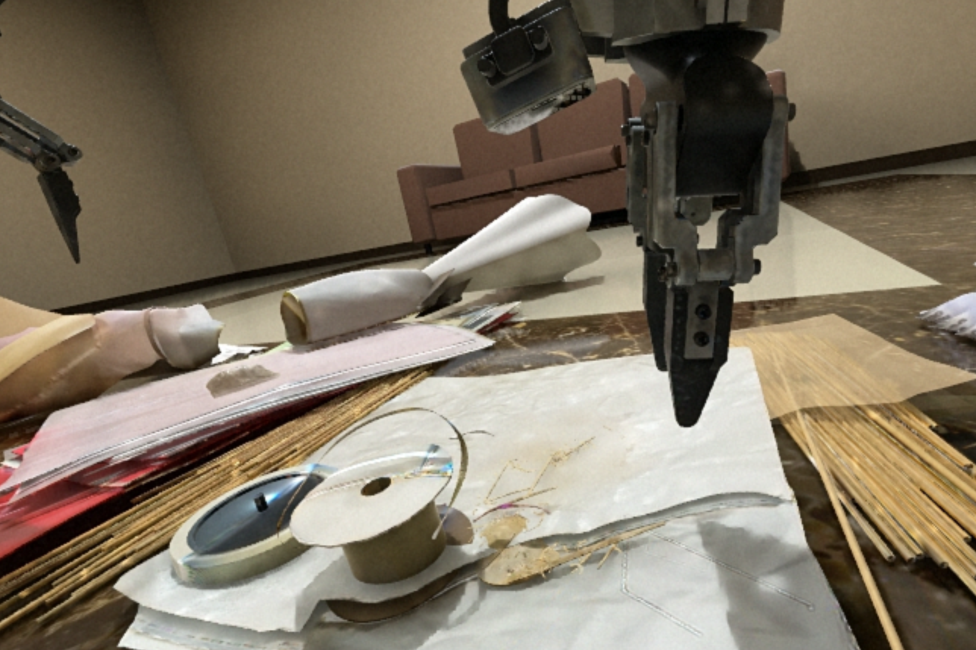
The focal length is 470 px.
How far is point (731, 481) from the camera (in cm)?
24.0
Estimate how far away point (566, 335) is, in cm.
60.6
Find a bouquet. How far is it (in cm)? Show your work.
Position in the image: (526, 235)
Edges: (280, 308), (587, 227)
Apparent span = sqrt((587 - 280)^2 + (308 - 227)^2) = 318 px
Physical span: about 56.5 cm
Distance = focal length * physical span / apparent span = 470 * 56.5 / 318 = 83.5 cm
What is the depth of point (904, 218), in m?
1.01
